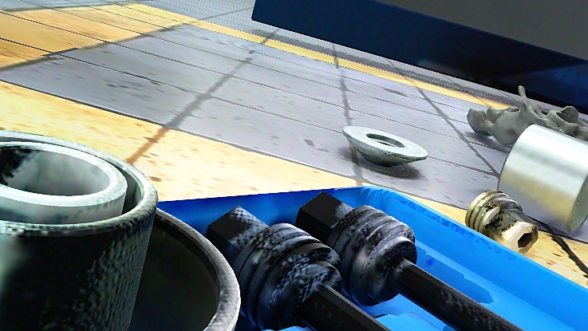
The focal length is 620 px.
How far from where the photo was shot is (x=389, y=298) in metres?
0.215

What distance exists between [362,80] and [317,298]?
952 mm

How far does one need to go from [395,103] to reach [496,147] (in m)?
0.183

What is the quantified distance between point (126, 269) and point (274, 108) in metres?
0.555

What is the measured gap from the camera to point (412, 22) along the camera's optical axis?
1367 mm

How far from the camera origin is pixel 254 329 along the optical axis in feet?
0.618

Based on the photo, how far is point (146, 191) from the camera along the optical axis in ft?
0.381

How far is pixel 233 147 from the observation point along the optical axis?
0.471m

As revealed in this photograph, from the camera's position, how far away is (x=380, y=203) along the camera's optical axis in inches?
10.48

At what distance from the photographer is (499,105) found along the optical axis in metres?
1.306

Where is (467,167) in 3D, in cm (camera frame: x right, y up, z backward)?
(17.6, -0.1, -63.5)

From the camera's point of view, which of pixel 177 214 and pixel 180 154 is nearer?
pixel 177 214

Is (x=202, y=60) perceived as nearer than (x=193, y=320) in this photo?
No

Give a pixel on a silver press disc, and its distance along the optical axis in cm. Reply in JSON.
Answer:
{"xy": [379, 150], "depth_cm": 51.2}

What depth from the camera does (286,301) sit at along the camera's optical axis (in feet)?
0.553

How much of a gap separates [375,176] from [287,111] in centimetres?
18.4

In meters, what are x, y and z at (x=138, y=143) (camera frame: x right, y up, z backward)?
(-0.106, 0.015, -0.419)

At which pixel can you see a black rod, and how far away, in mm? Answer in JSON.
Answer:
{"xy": [380, 273], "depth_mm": 204}
